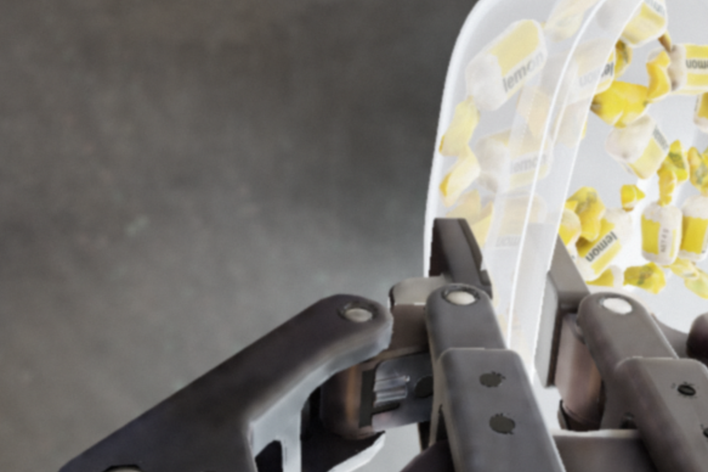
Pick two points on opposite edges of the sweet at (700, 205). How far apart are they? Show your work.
True size ≈ 5.0 cm
Edges: (696, 294), (703, 152)
Size in pixels = √((703 - 696)² + (294 - 152)²) = 142 px
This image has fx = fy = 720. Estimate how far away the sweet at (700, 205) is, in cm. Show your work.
Distance from the camera = focal length × true size / size in pixels = 720 × 5.0 / 142 = 25.4 cm
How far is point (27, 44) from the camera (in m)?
0.137
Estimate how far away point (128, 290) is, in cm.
17.1
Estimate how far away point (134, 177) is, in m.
0.160
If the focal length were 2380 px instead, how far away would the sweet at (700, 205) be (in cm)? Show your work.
Distance from the camera = focal length × true size / size in pixels = 2380 × 5.0 / 142 = 83.8 cm
